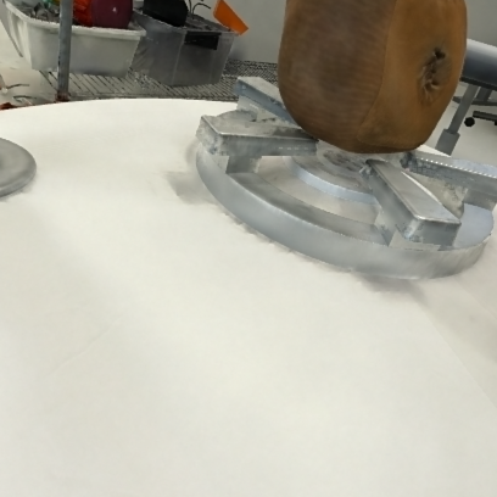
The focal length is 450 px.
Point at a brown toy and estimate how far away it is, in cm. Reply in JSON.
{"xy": [373, 28], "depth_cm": 14.6}
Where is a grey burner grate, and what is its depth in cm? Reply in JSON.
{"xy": [433, 238], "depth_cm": 13.6}
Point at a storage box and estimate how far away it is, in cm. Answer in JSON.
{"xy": [185, 55], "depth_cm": 122.2}
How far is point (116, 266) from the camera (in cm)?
11.9
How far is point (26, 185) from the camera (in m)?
0.140
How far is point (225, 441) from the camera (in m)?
0.085
